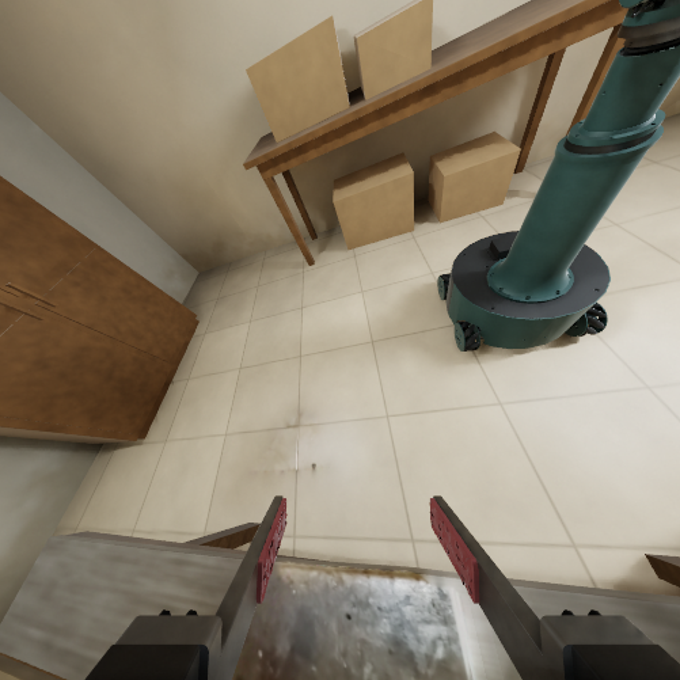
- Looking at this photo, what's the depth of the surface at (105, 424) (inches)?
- Looks like 43.7 inches.
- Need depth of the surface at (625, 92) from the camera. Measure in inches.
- Maybe 14.9 inches.
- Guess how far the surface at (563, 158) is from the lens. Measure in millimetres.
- 470 millimetres, roughly.
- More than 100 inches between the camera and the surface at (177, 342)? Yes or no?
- No
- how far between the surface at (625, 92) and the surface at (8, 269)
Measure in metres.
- I get 2.081 metres.
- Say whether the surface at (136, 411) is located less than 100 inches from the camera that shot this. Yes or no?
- Yes
